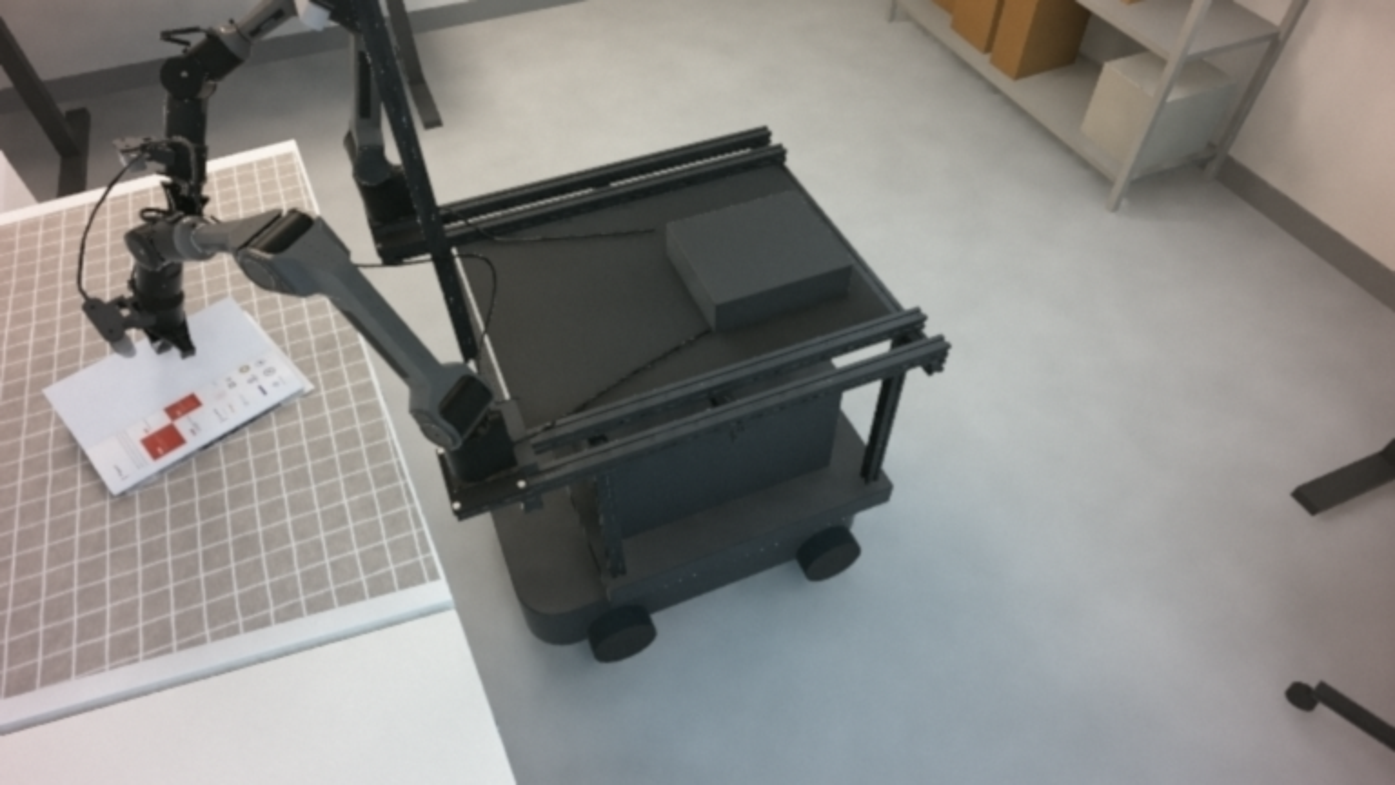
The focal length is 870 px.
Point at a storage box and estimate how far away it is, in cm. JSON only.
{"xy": [747, 277], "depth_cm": 147.5}
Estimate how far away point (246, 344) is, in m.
1.391
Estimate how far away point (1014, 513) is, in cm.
209.5
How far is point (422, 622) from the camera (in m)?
1.115
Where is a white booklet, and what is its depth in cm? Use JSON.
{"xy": [151, 433], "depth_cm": 128.9}
